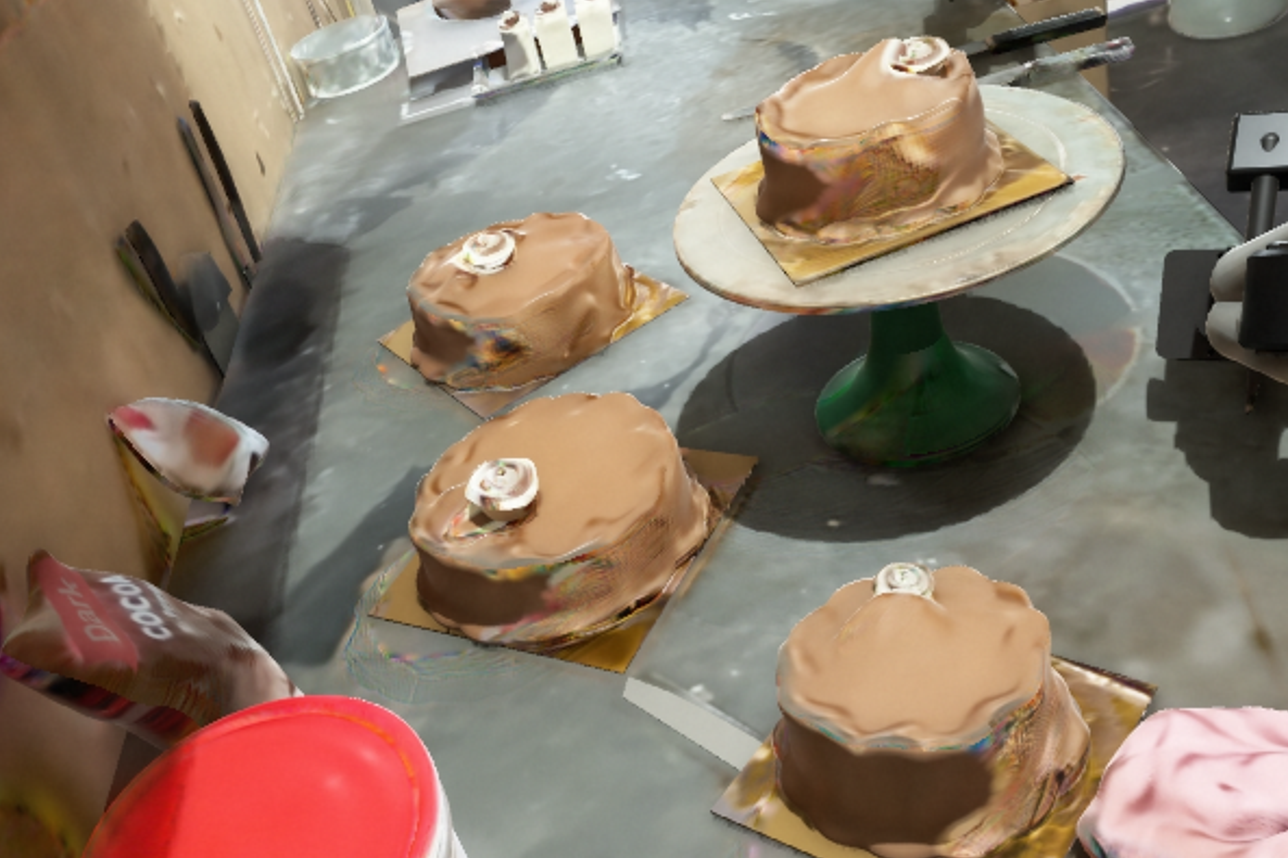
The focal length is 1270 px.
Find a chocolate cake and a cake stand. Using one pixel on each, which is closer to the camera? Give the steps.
Chocolate cake: at (854, 135), depth ~ 71.6 cm
Cake stand: at (926, 376), depth ~ 84.5 cm
Comparison: 71.6 < 84.5
Closer: chocolate cake
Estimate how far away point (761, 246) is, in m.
0.77
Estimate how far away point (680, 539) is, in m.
0.83
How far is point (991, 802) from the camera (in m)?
0.60
